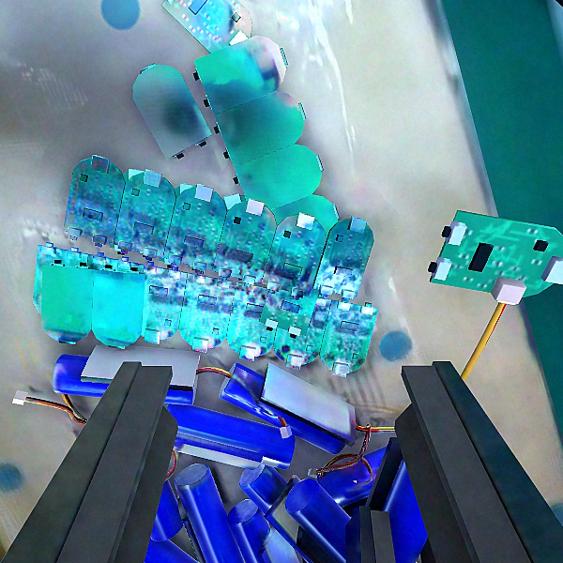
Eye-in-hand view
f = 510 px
Taking the green circuit board at (478,240) as the reference, the turquoise circuit board at (246,87) is farther away by 8 cm.
In camera coordinates, point (169,112) has a depth of 23 cm.
From the lens, point (82,458) is about 9 cm away.
The range from the camera to point (215,440) is 25 cm.
The range from the camera to point (121,214) is 24 cm.
The real-world distance between point (529,285) and the turquoise circuit board at (246,87) is approximately 14 cm.
Point (332,252) lies at roughly 24 cm from the camera.
The Euclidean distance from point (169,112) to point (332,252) measures 10 cm.
